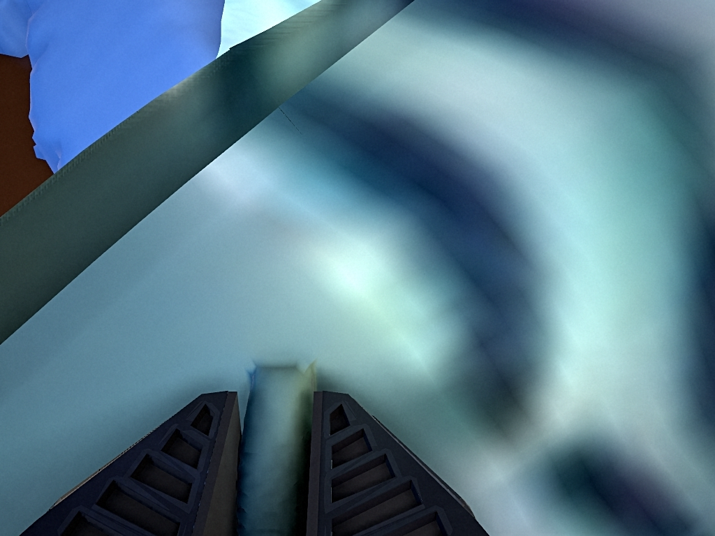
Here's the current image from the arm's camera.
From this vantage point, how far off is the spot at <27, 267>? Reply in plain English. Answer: The camera depth at the spot at <27, 267> is 6.7 inches.
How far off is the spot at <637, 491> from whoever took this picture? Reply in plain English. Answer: The estimated depth of the spot at <637, 491> from the camera is 4.5 inches.
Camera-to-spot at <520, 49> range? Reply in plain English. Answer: The camera is separated from the spot at <520, 49> by 4.3 inches.
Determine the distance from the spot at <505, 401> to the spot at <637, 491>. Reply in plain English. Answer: The straight-line distance between the spot at <505, 401> and the spot at <637, 491> is 1.1 inches.
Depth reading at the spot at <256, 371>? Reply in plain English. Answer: Along the camera's viewing axis, the spot at <256, 371> is 3.9 inches out.
